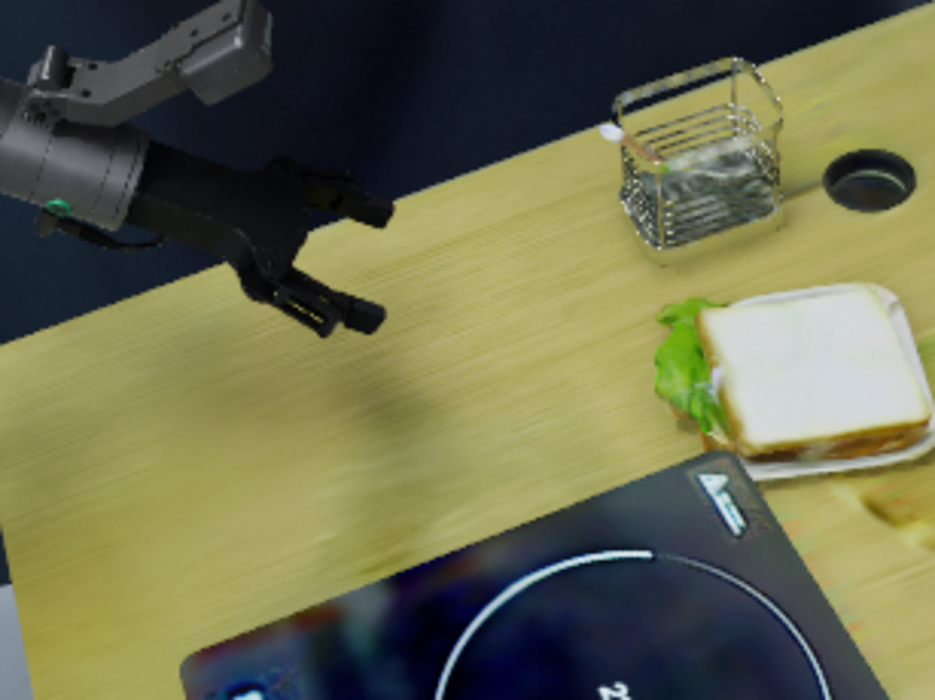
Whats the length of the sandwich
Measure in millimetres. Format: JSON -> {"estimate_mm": 154}
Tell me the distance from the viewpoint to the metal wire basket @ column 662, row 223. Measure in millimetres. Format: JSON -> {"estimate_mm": 1054}
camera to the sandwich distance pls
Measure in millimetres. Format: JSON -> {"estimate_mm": 957}
